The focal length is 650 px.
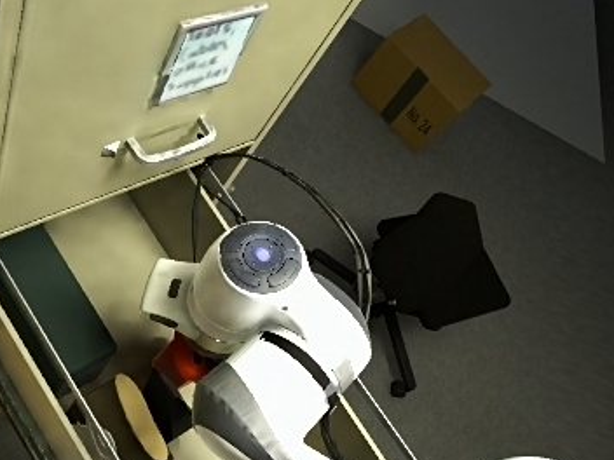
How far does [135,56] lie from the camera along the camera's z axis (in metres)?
0.49

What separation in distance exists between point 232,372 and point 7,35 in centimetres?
30.6

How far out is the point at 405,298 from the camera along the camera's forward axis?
200.0 centimetres

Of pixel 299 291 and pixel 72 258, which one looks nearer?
pixel 299 291

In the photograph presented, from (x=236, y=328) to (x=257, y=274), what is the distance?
0.08 metres

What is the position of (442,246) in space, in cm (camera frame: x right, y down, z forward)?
(37.7, 5.5, 194.5)

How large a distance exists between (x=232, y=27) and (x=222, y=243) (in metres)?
0.17

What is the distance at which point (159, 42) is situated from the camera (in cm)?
49.3

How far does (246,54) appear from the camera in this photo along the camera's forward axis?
1.978 ft

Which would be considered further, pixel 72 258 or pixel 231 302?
pixel 72 258

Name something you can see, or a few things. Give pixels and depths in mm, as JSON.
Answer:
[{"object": "paper note", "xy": [204, 54], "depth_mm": 542}, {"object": "chair", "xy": [447, 267], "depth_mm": 1960}]

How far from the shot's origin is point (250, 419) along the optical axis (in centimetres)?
50.9

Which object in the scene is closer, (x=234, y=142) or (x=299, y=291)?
(x=299, y=291)

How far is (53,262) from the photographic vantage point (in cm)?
78.7

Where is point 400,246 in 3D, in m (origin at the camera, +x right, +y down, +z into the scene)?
(0.264, 0.055, 1.970)

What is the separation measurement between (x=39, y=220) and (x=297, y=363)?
29.1 cm

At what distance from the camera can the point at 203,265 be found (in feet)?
1.85

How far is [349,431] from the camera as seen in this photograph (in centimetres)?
85.1
